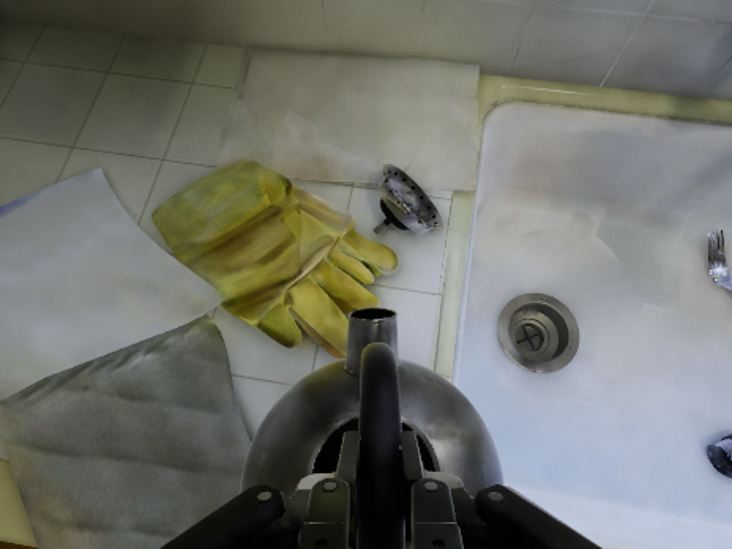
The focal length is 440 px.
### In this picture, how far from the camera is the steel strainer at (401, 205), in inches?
16.0 in

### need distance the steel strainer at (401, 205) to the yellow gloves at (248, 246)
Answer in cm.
14.9 cm

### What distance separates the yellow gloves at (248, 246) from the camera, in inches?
16.5 in

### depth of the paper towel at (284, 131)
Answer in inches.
19.9 in

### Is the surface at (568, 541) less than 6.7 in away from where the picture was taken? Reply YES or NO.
YES

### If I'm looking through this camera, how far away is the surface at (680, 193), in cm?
59.3 cm

